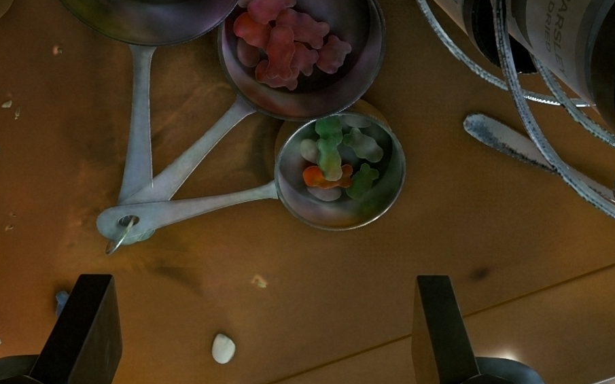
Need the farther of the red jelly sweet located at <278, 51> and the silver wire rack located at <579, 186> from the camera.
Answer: the red jelly sweet
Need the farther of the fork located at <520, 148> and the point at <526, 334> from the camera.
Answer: the point at <526, 334>
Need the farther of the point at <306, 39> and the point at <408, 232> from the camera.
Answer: the point at <408, 232>
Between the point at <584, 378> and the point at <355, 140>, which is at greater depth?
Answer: the point at <584, 378>
